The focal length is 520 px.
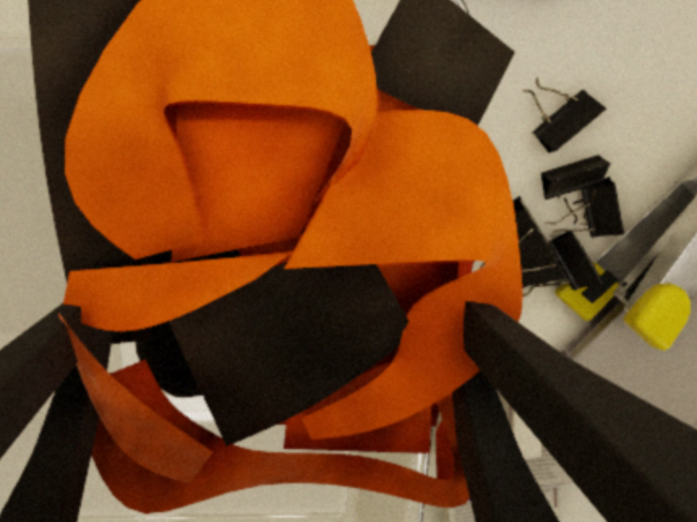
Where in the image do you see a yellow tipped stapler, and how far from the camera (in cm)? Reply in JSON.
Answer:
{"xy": [678, 269], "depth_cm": 21.2}

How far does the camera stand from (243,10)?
8.3 cm

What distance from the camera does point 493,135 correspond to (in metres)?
0.216

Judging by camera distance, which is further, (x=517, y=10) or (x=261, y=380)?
(x=517, y=10)

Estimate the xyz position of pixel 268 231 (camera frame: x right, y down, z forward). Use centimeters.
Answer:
(-1.7, -0.6, 10.6)

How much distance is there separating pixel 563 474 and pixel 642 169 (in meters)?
0.135

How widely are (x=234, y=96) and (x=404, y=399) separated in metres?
0.066

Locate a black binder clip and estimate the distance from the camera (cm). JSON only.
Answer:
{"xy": [607, 205], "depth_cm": 22.8}

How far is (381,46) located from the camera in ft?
0.335

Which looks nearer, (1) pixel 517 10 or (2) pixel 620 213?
(1) pixel 517 10

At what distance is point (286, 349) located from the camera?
10.5cm

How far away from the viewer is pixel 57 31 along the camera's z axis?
83 millimetres

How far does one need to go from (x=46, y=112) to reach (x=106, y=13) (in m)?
0.021

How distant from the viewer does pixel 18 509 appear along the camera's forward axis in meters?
0.086

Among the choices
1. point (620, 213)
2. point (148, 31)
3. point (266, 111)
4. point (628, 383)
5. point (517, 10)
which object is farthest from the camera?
point (628, 383)

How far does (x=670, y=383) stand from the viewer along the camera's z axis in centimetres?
24.9

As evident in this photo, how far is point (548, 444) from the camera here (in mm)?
79

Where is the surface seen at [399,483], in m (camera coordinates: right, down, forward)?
(0.010, 0.051, 0.126)

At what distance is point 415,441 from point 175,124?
0.090m
